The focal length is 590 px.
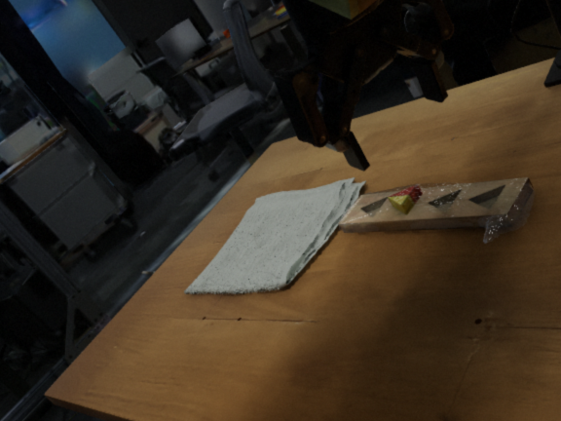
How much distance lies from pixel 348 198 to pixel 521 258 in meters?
0.287

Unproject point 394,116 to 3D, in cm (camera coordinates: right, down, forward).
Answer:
(17.3, -14.2, 89.7)

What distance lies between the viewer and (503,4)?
102.5 centimetres

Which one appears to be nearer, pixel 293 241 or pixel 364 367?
pixel 364 367

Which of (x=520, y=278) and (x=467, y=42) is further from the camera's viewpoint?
(x=467, y=42)

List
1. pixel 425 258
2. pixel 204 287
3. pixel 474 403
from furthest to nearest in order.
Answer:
pixel 204 287, pixel 425 258, pixel 474 403

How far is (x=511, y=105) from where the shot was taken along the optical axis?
0.712 m

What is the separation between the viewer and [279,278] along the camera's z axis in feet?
2.191

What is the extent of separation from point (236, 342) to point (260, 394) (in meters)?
0.103

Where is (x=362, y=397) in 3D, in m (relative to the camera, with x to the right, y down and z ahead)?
(0.064, 0.146, 0.460)

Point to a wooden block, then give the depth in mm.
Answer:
(454,201), 581 mm

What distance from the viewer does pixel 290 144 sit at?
1072 mm

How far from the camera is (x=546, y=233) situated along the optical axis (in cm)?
49.3

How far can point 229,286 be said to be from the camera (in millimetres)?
729

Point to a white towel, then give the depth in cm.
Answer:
[280,240], 75.1 cm

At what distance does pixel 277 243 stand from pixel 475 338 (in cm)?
34.6

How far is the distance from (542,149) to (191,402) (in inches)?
17.15

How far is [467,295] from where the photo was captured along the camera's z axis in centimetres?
48.6

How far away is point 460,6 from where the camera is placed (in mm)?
1047
